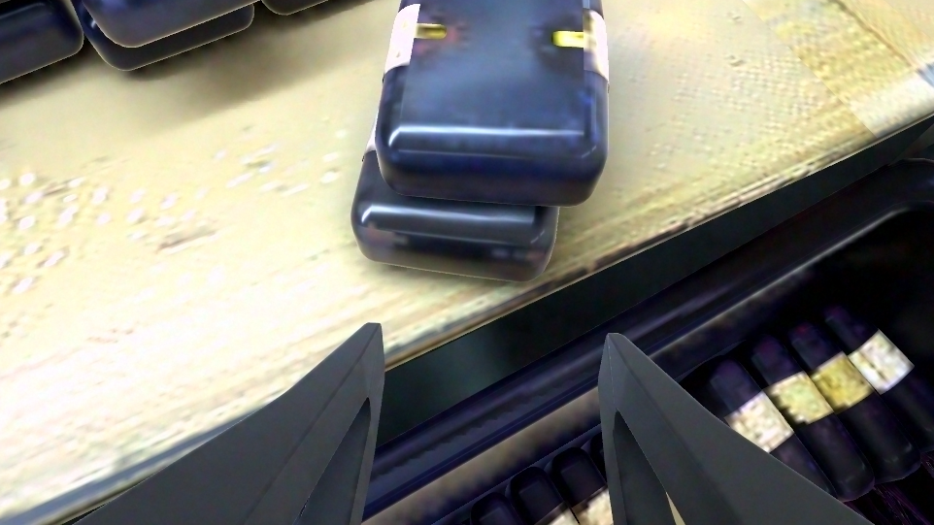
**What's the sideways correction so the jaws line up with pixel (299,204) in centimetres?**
left 6.3

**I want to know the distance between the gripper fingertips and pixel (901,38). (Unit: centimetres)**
22.1

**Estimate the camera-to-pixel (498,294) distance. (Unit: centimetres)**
17.3

